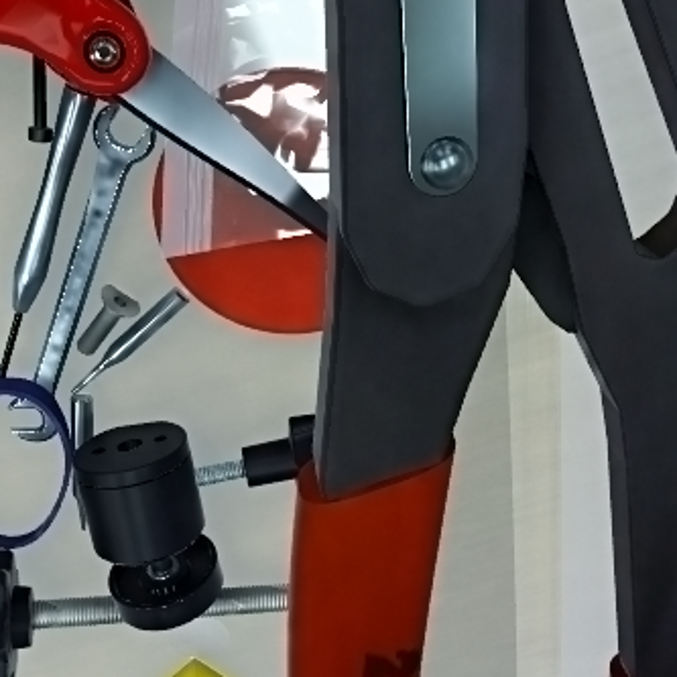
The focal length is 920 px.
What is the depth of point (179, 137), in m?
0.191
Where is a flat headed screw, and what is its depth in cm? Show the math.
Pixel: (120, 308)
Endpoints: (99, 347), (123, 293)
Size in pixels = sqrt((123 - 99)**2 + (347 - 293)**2) = 59 px
True size ~ 1.5 cm
Distance from the camera = focal length * true size / size in pixels = 920 * 1.5 / 59 = 23.4 cm
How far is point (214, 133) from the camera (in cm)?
19.2
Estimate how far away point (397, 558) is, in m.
0.091
